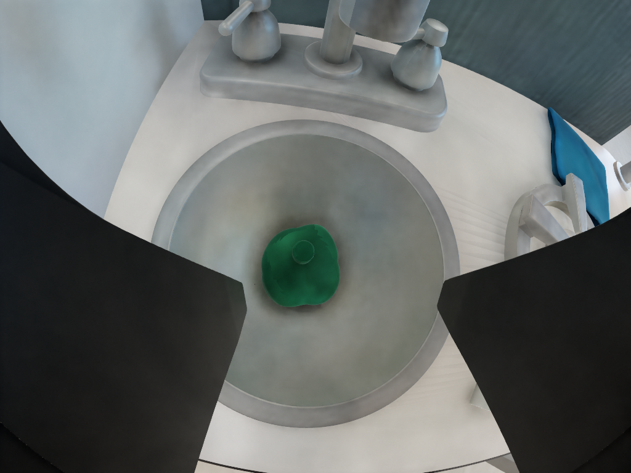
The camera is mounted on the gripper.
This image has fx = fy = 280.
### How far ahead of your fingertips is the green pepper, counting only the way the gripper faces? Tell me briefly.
Approximately 6 cm.

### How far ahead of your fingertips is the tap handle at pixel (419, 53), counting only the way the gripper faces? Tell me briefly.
Approximately 9 cm.

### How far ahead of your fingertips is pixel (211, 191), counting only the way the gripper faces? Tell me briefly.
Approximately 7 cm.

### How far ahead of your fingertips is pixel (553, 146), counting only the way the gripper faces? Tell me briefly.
Approximately 13 cm.

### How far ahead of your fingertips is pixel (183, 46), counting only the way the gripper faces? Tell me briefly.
Approximately 14 cm.

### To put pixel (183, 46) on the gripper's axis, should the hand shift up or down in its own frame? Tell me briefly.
Move the gripper up.

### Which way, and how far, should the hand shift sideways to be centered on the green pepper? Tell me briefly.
Probably 2 cm to the left.

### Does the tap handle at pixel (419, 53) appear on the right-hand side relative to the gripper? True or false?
true

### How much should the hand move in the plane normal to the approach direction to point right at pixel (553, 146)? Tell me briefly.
Go 20 cm to the right and 5 cm up.

